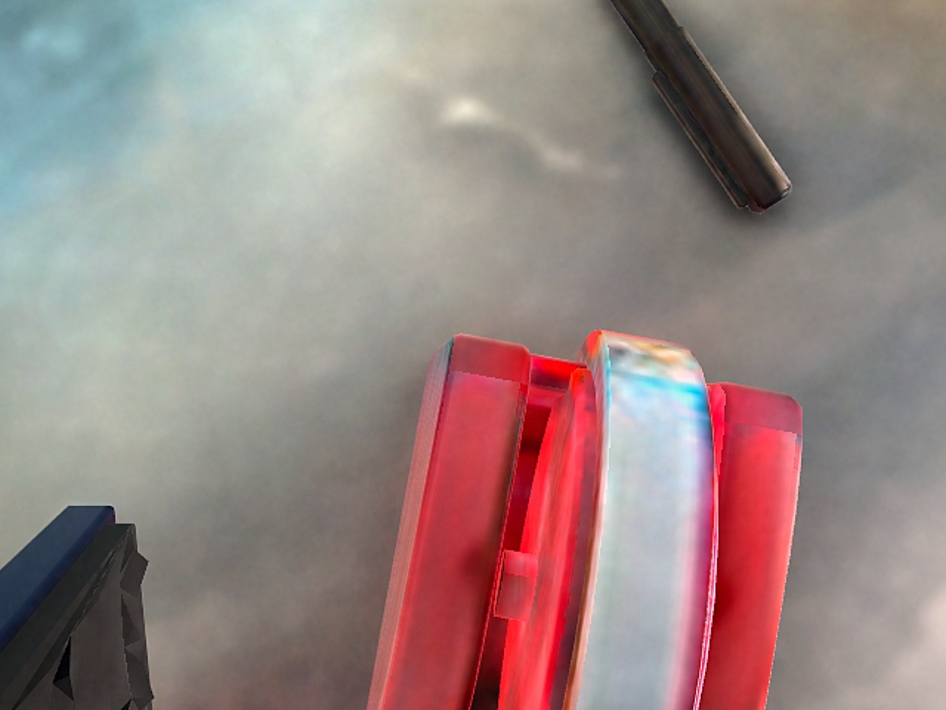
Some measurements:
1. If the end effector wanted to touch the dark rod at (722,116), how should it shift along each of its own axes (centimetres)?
4.2 cm to the right, 4.1 cm up, 14.2 cm forward.
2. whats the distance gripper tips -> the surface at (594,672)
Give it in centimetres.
2.9 cm.
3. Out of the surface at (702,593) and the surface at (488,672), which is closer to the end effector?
The surface at (702,593).
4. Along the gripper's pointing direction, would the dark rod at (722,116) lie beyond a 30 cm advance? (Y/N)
N.
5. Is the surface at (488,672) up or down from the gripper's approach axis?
Down.
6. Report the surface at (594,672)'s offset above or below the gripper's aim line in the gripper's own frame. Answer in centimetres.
1.6 cm down.
